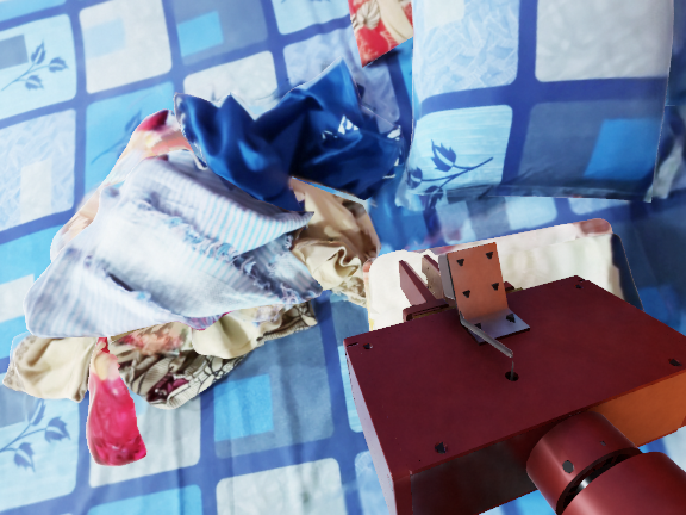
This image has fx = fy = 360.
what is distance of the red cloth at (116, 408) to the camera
The red cloth at (116, 408) sits 521 millimetres from the camera.

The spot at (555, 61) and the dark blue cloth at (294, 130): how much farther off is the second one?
The extra depth of the dark blue cloth at (294, 130) over the spot at (555, 61) is 157 millimetres.

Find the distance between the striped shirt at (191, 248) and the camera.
In camera coordinates, the striped shirt at (191, 248) has a depth of 489 millimetres.

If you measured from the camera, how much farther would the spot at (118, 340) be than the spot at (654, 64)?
The distance from the camera to the spot at (118, 340) exceeds that to the spot at (654, 64) by 175 millimetres.

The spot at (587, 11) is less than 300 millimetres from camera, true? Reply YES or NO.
NO

